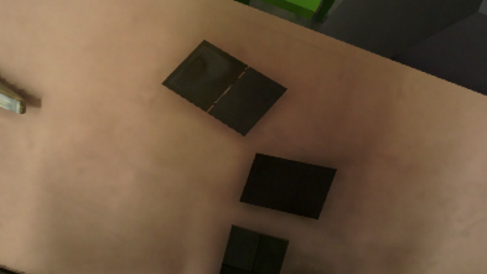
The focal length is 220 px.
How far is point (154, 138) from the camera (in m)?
0.105
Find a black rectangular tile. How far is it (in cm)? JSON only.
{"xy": [267, 92], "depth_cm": 10.0}
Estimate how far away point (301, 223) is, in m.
0.109
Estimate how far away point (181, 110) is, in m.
0.104
